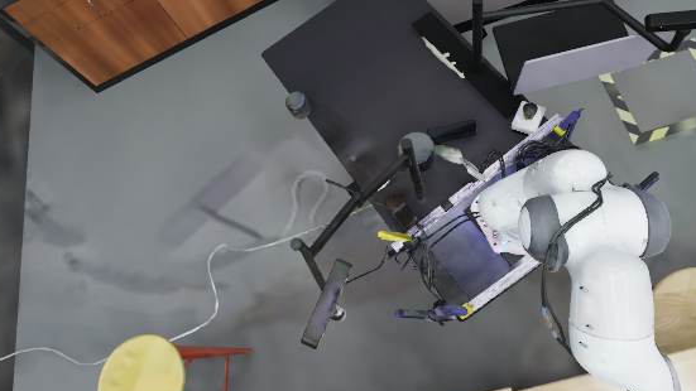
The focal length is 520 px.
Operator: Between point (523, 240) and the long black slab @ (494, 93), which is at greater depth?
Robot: The long black slab @ (494, 93)
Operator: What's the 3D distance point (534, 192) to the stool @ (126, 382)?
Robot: Around 1.59 meters
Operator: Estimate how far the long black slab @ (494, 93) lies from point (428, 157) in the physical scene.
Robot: Around 0.31 meters
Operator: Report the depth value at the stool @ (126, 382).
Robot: Around 1.84 meters
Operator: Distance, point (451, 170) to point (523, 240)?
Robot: Around 0.76 meters
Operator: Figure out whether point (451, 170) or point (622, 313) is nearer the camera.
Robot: Point (622, 313)
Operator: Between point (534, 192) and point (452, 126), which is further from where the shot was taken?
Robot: Point (452, 126)
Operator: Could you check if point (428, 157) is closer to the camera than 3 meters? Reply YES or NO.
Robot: YES
